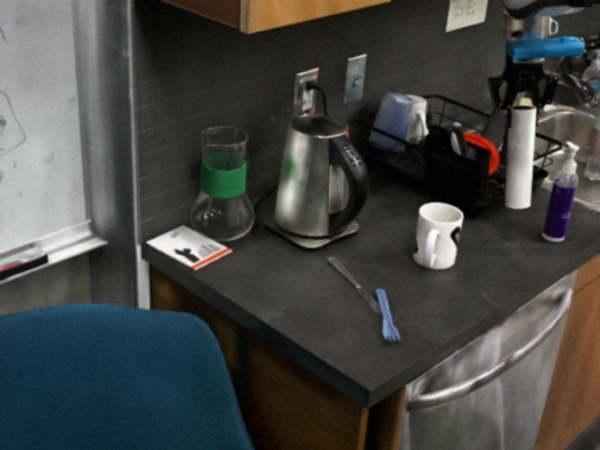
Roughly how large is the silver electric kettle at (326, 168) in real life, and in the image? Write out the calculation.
Actual size ≈ 24.8 cm
Endpoints: (315, 239), (334, 117)
Size in pixels = √((334 - 315)² + (239 - 117)²) = 123 px
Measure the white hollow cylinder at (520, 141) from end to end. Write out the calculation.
Actual size ≈ 21.1 cm
Endpoints: (516, 208), (523, 105)
Size in pixels = √((523 - 516)² + (208 - 105)²) = 103 px
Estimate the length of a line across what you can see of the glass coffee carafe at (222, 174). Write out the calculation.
Actual size ≈ 22.9 cm
Endpoints: (222, 126), (222, 240)
Size in pixels = 240 - 126 = 114 px
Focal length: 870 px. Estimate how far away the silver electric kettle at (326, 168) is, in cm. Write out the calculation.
Distance from the camera = focal length · actual size / size in pixels = 870 · 24.8 / 123 = 175.4 cm
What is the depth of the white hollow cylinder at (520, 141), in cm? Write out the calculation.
Distance from the camera = focal length · actual size / size in pixels = 870 · 21.1 / 103 = 178.2 cm
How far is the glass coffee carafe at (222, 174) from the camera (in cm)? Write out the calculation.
Distance from the camera = focal length · actual size / size in pixels = 870 · 22.9 / 114 = 174.8 cm
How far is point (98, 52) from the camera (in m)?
1.61
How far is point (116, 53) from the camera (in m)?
1.57
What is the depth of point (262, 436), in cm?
168.8
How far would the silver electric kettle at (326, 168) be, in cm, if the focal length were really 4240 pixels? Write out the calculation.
Distance from the camera = focal length · actual size / size in pixels = 4240 · 24.8 / 123 = 854.9 cm
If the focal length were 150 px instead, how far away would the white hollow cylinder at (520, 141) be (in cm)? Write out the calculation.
Distance from the camera = focal length · actual size / size in pixels = 150 · 21.1 / 103 = 30.7 cm
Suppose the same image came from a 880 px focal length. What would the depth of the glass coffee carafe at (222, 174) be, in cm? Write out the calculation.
Distance from the camera = focal length · actual size / size in pixels = 880 · 22.9 / 114 = 176.8 cm
